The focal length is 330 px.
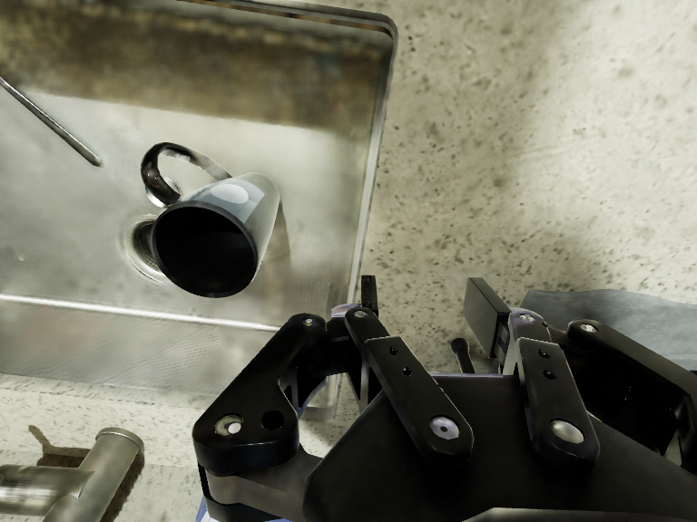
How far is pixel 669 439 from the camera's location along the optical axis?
0.316 ft

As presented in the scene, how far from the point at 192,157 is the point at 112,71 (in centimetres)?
14.3

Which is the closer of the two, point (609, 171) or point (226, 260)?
point (609, 171)

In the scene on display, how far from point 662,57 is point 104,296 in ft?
2.13

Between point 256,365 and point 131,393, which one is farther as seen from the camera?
point 131,393

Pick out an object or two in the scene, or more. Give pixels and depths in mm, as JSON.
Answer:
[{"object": "black mug", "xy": [209, 227], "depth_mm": 345}]

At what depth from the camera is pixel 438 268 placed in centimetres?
27.8

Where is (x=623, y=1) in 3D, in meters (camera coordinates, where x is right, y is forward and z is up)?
(0.155, 0.188, 0.147)

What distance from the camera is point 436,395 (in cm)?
7.9

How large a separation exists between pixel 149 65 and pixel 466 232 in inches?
14.15

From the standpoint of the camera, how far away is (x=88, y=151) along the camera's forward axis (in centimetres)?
38.4

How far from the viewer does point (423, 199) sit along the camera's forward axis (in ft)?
0.81

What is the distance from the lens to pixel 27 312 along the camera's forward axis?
47.8 centimetres

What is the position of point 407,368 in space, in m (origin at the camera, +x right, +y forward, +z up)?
(0.015, 0.085, -0.028)

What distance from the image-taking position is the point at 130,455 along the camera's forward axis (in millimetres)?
393

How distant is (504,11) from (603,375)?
19.9cm

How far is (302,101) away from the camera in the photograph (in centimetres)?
35.7

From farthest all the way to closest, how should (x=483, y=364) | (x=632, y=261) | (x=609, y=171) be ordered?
(x=483, y=364), (x=632, y=261), (x=609, y=171)
